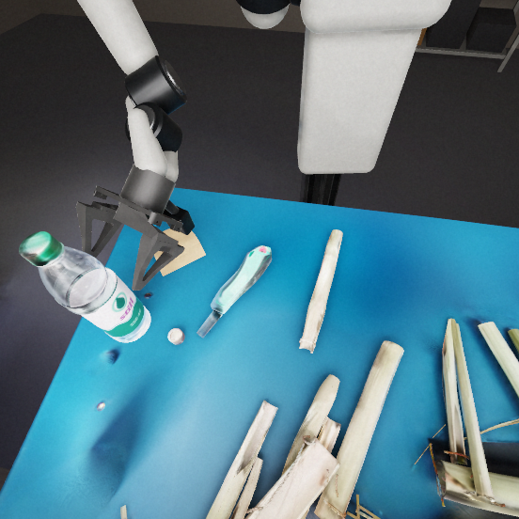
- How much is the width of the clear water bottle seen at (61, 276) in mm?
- about 68 mm
